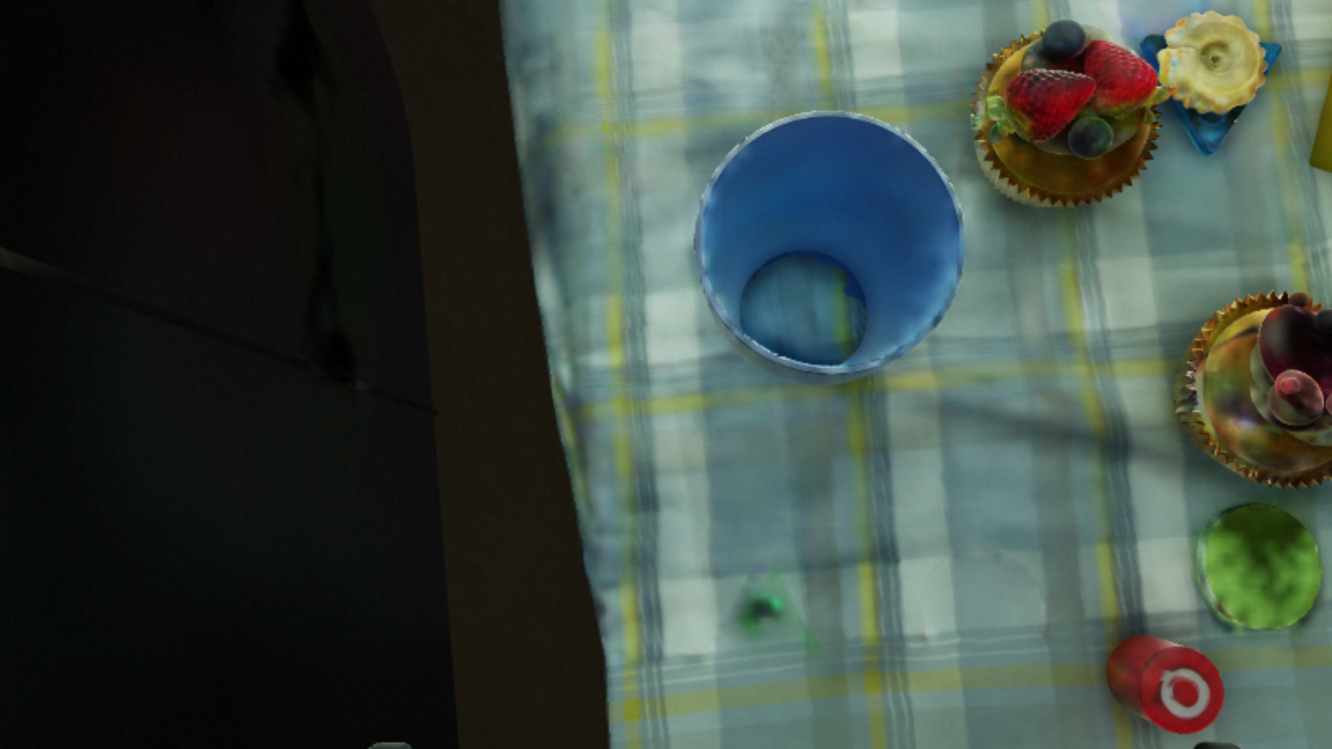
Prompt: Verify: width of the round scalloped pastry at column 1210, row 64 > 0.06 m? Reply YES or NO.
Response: NO.

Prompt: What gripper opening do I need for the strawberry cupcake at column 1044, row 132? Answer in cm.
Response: 6.8 cm.

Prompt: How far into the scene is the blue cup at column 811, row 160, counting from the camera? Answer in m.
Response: 0.312 m.

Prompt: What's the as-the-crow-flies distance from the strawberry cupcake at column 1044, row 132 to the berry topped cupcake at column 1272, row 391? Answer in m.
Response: 0.110 m.

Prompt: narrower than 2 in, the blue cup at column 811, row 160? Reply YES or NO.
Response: NO.

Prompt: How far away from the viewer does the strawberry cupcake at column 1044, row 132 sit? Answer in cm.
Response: 32.4 cm.

